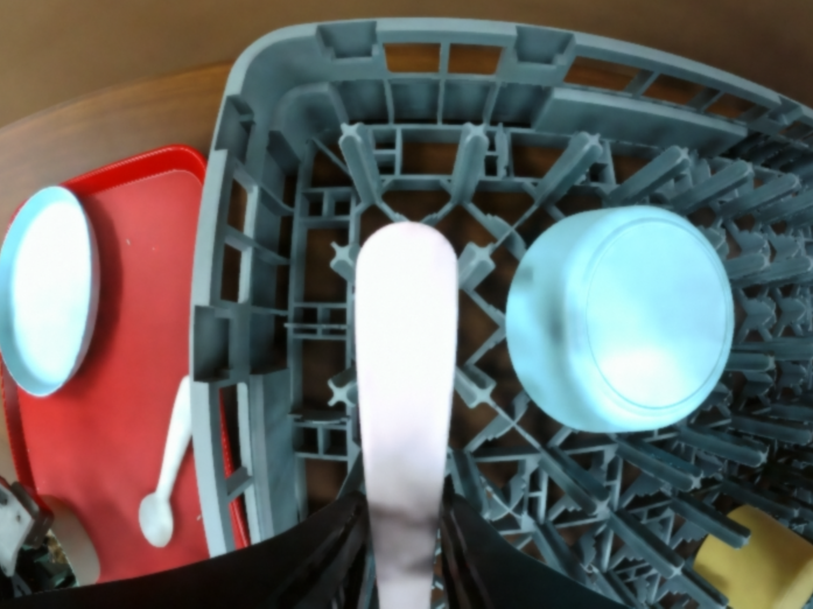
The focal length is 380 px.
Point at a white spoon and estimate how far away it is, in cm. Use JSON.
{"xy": [151, 512], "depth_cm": 19.6}
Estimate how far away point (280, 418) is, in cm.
18.5
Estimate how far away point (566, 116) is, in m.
0.209
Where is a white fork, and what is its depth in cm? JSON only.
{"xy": [400, 440], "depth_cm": 7.1}
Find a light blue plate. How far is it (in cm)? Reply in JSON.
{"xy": [30, 338], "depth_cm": 21.5}
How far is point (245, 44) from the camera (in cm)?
25.0
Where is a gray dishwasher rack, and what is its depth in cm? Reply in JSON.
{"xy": [303, 112], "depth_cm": 20.5}
